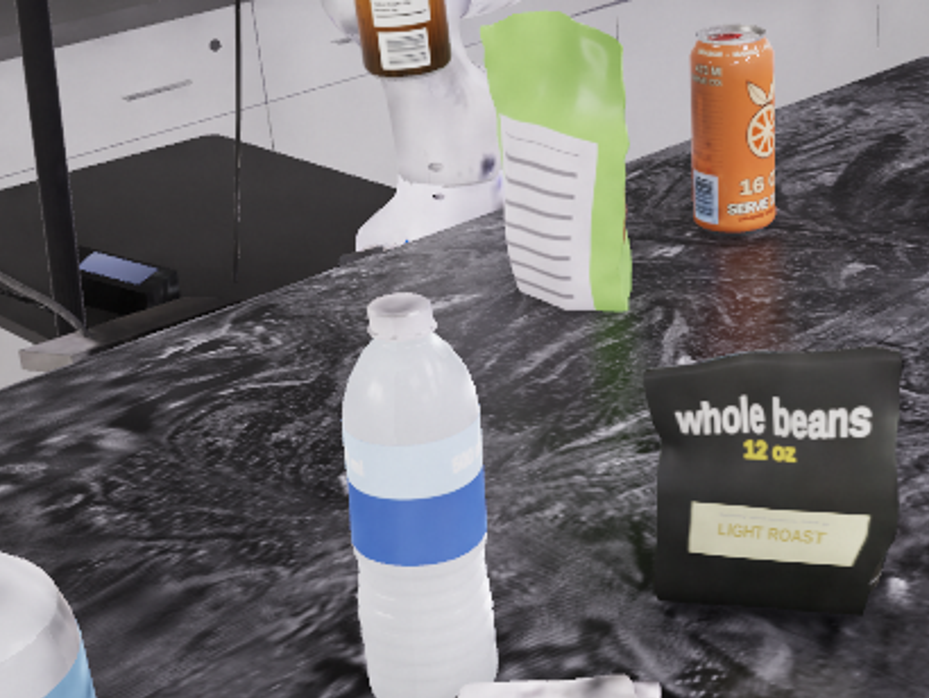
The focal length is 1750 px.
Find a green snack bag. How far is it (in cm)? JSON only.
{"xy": [567, 177], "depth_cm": 124.3}
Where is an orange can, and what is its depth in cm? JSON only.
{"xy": [735, 157], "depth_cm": 137.2}
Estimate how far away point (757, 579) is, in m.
0.915
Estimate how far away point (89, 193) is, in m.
2.338
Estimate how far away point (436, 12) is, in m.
1.100
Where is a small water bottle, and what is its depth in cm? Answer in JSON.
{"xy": [433, 619], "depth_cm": 83.2}
